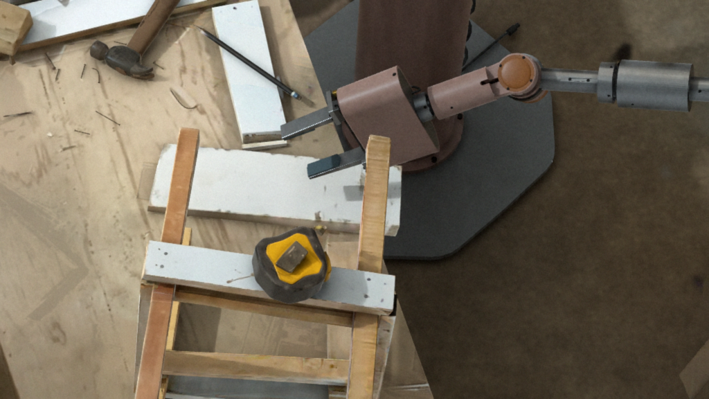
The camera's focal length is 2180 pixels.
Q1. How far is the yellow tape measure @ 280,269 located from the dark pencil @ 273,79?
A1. 0.54 metres

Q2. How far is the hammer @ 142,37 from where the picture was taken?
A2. 2.96 metres

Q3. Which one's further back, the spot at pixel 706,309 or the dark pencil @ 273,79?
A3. the spot at pixel 706,309

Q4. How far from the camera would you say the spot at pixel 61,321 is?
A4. 2.77 metres

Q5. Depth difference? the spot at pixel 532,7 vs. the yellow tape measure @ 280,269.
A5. 1.47 metres

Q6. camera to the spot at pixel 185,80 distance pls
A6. 2.96 metres

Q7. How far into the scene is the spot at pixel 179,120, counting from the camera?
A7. 2.93 metres

